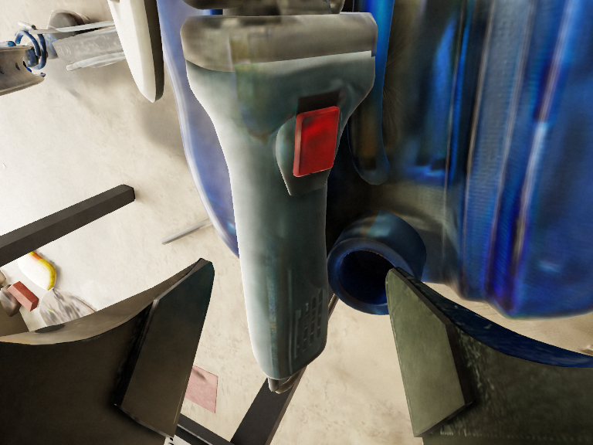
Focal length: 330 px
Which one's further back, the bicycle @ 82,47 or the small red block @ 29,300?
The small red block is the more distant one.

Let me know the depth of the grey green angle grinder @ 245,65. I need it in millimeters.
I'd estimate 108 mm.

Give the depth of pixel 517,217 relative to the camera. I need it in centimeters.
Close to 15.3 cm.

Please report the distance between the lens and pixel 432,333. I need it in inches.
Its depth is about 3.9 in.

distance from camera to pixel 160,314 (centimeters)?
The depth is 9.8 cm.

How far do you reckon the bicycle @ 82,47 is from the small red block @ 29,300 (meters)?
It's about 1.478 m.

